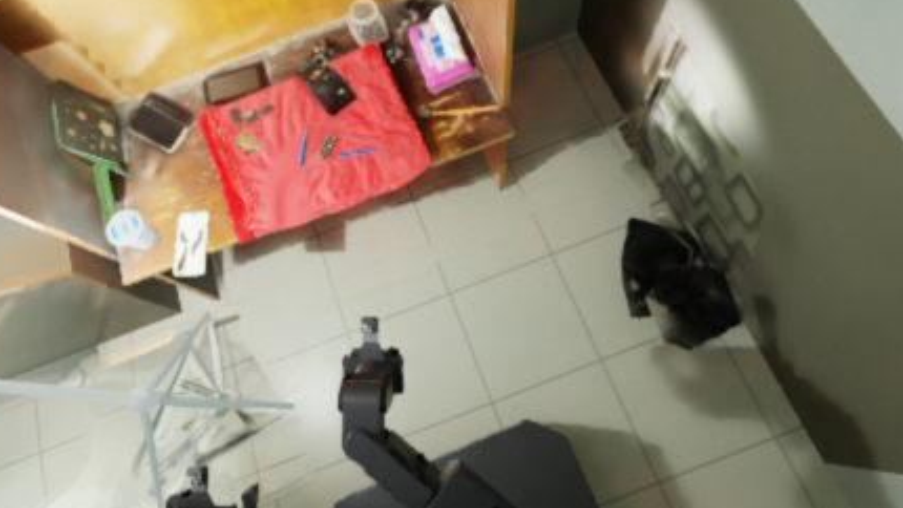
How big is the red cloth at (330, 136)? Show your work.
True span ~ 44.8 cm
Edges: (220, 180), (407, 107)
Apparent span = sqrt((407 - 220)**2 + (180 - 107)**2) = 201 px
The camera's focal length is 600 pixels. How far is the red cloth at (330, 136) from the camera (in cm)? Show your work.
Depth = focal length * true span / apparent span = 600 * 44.8 / 201 = 133.7 cm
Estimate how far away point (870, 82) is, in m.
0.93
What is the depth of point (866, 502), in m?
1.38
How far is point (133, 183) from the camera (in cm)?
140.0
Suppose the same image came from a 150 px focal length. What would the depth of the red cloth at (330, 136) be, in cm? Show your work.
Depth = focal length * true span / apparent span = 150 * 44.8 / 201 = 33.4 cm
